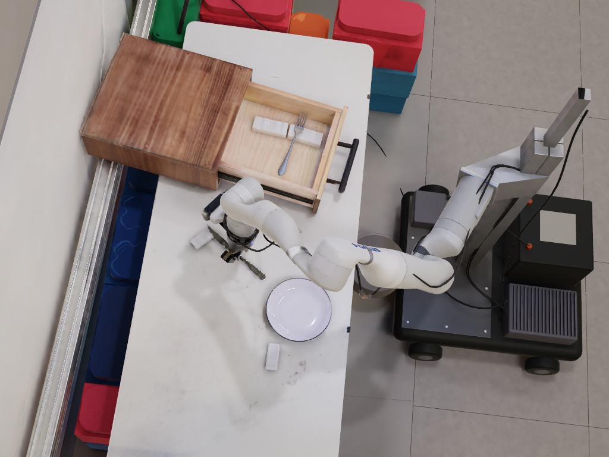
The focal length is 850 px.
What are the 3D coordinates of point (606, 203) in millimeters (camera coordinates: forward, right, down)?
(3196, 1133, -95)

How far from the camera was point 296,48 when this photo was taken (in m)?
2.701

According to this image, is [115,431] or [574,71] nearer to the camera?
[115,431]

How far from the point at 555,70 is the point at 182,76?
1653 millimetres

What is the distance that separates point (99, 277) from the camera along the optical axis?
293.7 centimetres

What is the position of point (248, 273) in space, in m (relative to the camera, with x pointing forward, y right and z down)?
(2.412, -0.159, 0.127)

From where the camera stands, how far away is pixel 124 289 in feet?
8.445

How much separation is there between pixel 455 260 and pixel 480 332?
10.12 inches

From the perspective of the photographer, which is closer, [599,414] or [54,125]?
[54,125]

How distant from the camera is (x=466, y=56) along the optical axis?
3390 millimetres

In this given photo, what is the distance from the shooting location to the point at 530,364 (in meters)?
2.852

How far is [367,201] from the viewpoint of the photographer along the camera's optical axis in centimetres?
312.3

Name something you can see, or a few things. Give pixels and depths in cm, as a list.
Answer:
- brown wooden box (206,144): 239.5 cm
- silver fork (282,171): 250.2 cm
- round white dish (298,306): 237.4 cm

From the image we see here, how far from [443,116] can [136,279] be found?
54.44 inches

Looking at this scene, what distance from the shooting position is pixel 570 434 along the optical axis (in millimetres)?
2863

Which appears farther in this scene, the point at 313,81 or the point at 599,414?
the point at 599,414

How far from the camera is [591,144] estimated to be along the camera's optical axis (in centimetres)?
328.4

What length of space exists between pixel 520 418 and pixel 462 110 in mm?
1179
